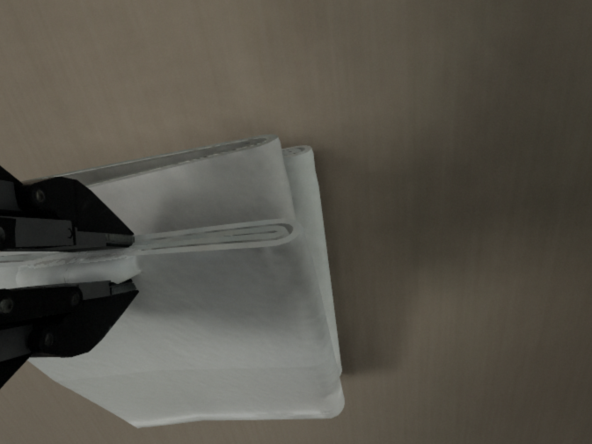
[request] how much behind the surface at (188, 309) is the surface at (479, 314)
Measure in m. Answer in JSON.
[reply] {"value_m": 0.12}
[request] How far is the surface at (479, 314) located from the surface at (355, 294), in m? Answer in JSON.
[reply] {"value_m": 0.09}
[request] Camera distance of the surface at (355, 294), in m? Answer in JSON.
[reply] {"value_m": 0.27}
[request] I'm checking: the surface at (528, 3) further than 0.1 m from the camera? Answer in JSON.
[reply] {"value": true}
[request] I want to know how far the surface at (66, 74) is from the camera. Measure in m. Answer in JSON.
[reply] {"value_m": 0.21}
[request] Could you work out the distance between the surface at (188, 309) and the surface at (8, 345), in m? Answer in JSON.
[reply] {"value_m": 0.07}
